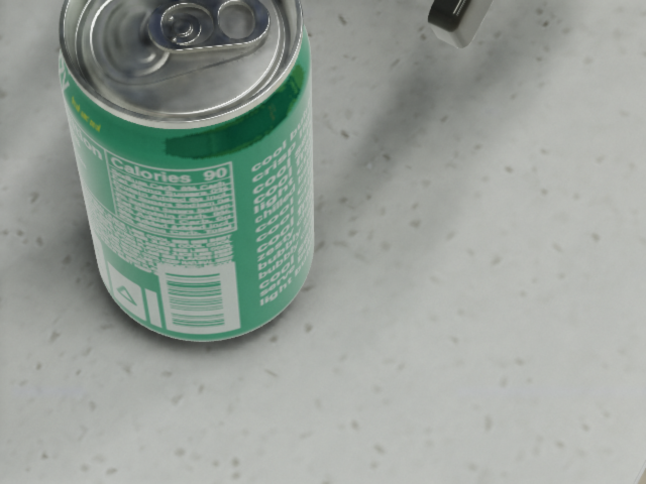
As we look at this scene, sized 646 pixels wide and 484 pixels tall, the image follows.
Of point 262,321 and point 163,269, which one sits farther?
point 262,321

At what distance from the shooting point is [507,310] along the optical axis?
51.0 centimetres

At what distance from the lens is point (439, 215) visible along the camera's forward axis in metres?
0.525

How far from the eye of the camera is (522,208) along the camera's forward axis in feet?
1.726

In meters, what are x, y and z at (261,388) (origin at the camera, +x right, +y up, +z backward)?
(-0.016, -0.038, -0.498)

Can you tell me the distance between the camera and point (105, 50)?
1.399 feet

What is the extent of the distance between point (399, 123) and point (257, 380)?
0.292 ft

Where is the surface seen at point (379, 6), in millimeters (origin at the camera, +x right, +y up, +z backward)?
(16, 69, -562)

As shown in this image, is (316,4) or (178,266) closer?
(178,266)

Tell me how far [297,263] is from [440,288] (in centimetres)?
4.6

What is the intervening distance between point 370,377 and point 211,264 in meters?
0.063

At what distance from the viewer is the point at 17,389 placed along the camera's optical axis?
1.635ft

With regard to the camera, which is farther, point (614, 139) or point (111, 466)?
point (614, 139)

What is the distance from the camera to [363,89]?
54.7 centimetres

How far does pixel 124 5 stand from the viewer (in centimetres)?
43.2

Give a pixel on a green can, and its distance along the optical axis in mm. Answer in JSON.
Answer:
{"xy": [235, 87], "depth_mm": 421}

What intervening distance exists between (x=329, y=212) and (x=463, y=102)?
0.172 ft

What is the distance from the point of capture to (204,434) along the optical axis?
0.492m
